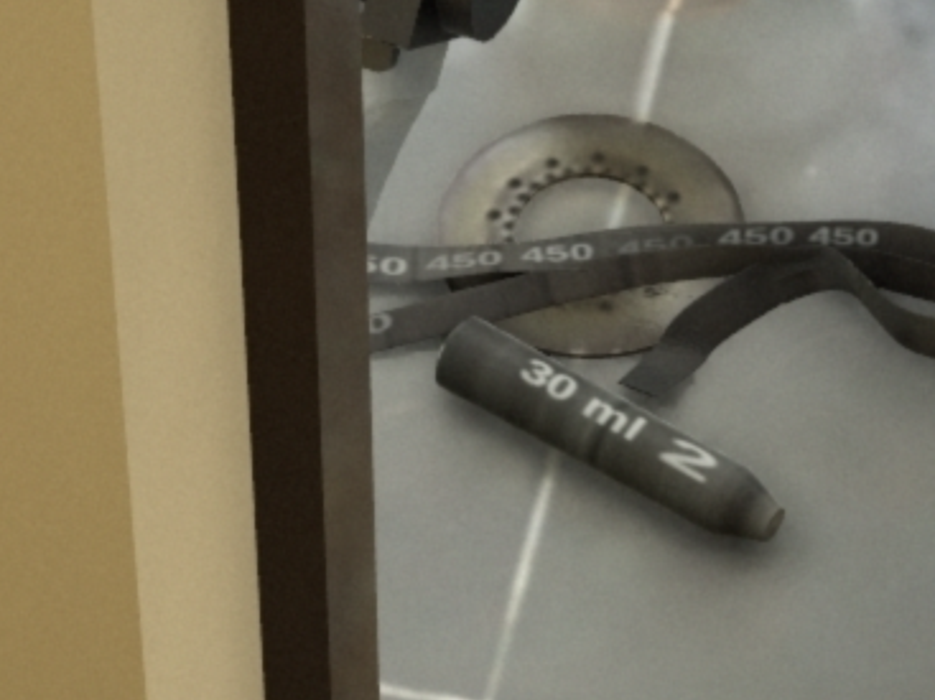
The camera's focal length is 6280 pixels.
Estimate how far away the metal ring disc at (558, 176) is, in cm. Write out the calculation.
Actual span ≈ 8.8 cm
Edges: (446, 187), (715, 162)
Span in the image = √((715 - 446)² + (187 - 162)²) = 270 px
Distance from the camera = focal length × actual span / span in the image = 6280 × 8.8 / 270 = 204.7 cm
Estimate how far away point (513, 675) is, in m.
1.921
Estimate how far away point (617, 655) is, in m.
1.927
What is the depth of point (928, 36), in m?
2.086
